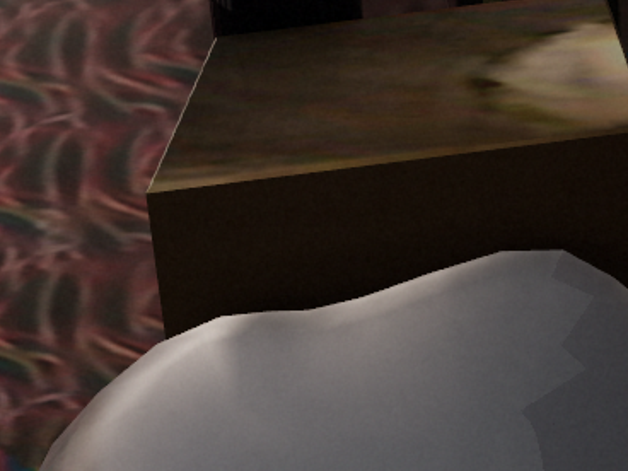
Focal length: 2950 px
(1) How far is the point at 500,94 from where the picture was taken? Tell me briefly.
Solution: 1.150 m.
(2) Which is closer: the point at 531,415, the point at 147,229? Tell me briefly.
Solution: Closer: the point at 531,415
(3) Looking at this photo, what's the depth of the point at 314,386? Tell me briefly.
Solution: I'd estimate 1.016 m.
(4) From the point at 147,229, how far is the point at 593,113? Tell me briefly.
Solution: I get 0.247 m.
(5) Give an estimate of the distance between the point at 500,94 and the point at 314,386. Tell me briefly.
Solution: They're about 0.186 m apart.
(6) What's the camera depth reading for the point at 593,113? Tell me briefly.
Solution: 1.135 m.
(7) Compute the norm of the vector from the point at 362,191 to the point at 531,415. Tell me briefly.
Solution: My estimate is 0.171 m.
